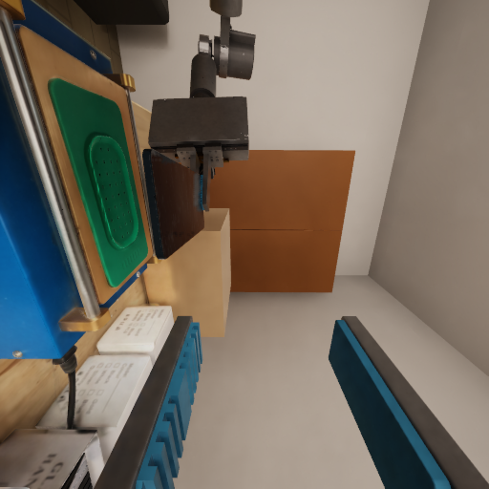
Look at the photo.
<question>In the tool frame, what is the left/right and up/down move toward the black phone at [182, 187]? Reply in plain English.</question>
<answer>In gripper coordinates, pointing the fingers straight at the black phone at [182, 187] calls for a shift of 7 cm left and 5 cm up.</answer>
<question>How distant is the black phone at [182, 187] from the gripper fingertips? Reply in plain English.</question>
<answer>That's about 16 cm.</answer>
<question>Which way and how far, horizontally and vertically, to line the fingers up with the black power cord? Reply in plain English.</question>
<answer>Adjust 20 cm left and 15 cm down.</answer>
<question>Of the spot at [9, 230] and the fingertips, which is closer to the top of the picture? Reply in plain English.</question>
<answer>The spot at [9, 230] is nearer the top of the picture than the fingertips.</answer>
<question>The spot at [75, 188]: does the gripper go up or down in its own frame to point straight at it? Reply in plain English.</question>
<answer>For pointing at the spot at [75, 188], the required vertical shift in the gripper's own frame is up.</answer>
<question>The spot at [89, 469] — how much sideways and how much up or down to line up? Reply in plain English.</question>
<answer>Move 18 cm left and 25 cm down to align with the spot at [89, 469].</answer>
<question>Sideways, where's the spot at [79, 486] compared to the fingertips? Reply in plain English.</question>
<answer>Just about 18 cm left.</answer>
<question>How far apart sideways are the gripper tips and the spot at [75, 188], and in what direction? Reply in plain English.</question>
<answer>14 cm left to line up with the spot at [75, 188].</answer>
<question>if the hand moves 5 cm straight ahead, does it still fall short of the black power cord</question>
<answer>Yes.</answer>
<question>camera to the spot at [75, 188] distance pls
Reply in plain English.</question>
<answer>16 cm or so.</answer>
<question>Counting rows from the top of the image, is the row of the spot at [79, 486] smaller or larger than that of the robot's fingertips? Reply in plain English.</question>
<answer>The row number is larger for the spot at [79, 486].</answer>
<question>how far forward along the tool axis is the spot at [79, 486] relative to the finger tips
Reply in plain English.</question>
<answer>That'd be 5 cm.</answer>
